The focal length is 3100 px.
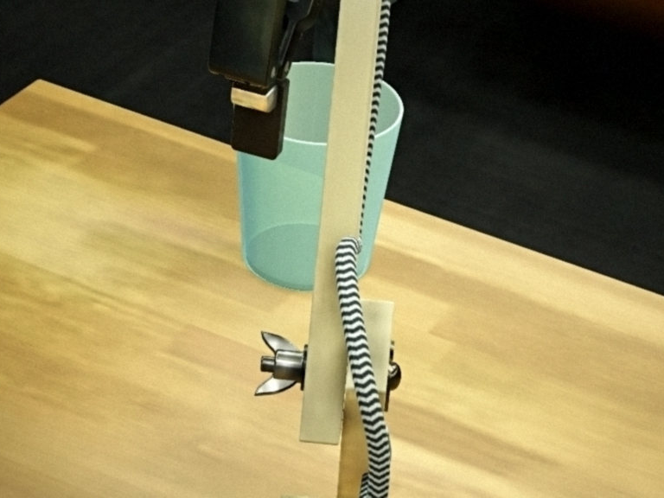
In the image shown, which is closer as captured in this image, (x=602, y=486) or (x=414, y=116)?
(x=602, y=486)

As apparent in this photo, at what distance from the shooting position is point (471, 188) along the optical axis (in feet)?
9.583

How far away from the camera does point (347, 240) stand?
2.975ft

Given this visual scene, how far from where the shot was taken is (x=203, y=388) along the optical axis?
1.326m

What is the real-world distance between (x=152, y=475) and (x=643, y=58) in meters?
1.873

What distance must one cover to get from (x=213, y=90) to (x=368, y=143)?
2.133m

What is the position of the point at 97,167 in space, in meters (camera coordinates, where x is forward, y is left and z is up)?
(1.479, 0.112, 0.039)

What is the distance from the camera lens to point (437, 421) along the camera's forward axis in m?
1.318

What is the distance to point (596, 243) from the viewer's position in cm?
285.3

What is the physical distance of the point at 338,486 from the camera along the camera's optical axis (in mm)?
984

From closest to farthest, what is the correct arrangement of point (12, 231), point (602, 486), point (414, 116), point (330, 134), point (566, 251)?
point (330, 134) → point (602, 486) → point (12, 231) → point (566, 251) → point (414, 116)

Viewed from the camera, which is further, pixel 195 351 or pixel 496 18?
pixel 496 18

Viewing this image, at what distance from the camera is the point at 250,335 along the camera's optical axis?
136.5 centimetres

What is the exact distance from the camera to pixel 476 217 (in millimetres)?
2877

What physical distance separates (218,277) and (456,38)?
1.800 meters

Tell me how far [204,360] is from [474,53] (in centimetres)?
183.9

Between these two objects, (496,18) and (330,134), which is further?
(496,18)

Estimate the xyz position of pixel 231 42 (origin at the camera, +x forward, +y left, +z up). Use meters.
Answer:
(1.285, 0.042, 0.086)

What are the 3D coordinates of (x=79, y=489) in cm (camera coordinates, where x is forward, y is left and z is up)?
(125.8, 10.2, -9.8)

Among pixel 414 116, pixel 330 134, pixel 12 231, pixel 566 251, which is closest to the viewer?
pixel 330 134

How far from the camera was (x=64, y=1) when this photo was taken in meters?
3.185

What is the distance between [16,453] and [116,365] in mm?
79

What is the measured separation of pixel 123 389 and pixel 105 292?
77 millimetres
